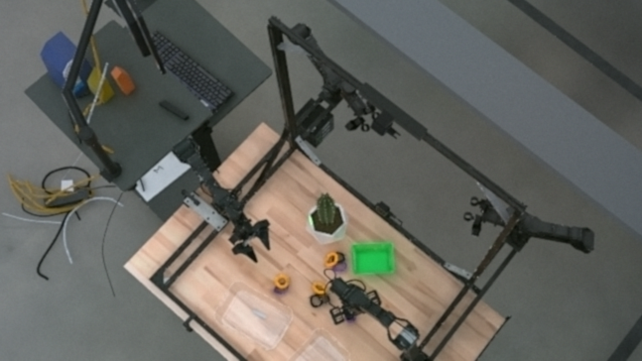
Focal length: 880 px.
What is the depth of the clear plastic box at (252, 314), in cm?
324.7
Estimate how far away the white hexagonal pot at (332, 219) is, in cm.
329.5
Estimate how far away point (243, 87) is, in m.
3.558
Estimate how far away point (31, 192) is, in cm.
423.2
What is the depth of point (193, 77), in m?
3.536
